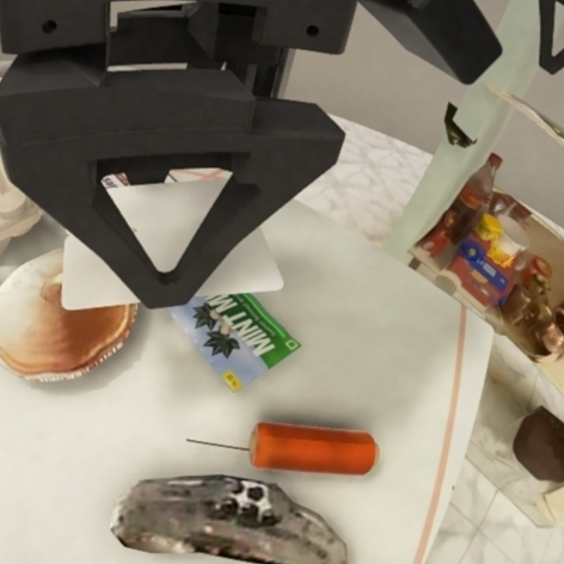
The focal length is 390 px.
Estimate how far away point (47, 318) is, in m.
0.165
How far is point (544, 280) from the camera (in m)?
0.668
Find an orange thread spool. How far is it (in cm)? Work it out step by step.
Pixel: (355, 446)
Edges: (281, 470), (285, 424)
Size in pixels = √((285 − 281)² + (470 − 424)²) = 46 px
True size ≈ 2.0 cm
Distance from the camera = focal length × true size / size in pixels = 390 × 2.0 / 46 = 17.0 cm
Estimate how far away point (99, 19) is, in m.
0.045
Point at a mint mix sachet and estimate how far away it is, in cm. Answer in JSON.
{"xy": [222, 320], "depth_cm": 19.8}
